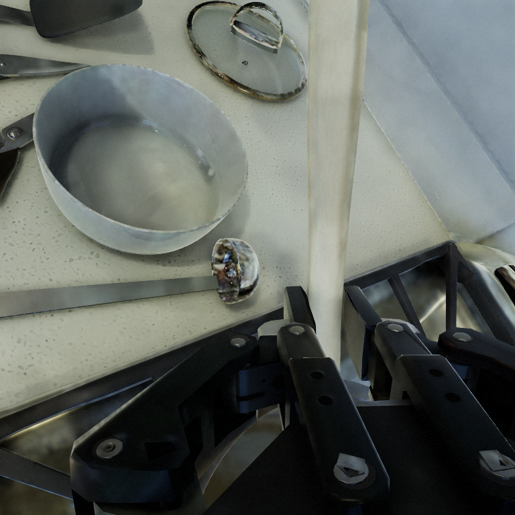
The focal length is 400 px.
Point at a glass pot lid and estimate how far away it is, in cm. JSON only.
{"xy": [248, 64], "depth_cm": 51.9}
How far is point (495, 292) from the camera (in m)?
0.480
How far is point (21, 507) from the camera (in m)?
0.254
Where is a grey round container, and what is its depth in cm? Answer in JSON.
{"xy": [182, 176], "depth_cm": 41.4}
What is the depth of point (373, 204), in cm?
53.1
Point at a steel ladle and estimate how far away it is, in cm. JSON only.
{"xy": [242, 281], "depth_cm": 33.2}
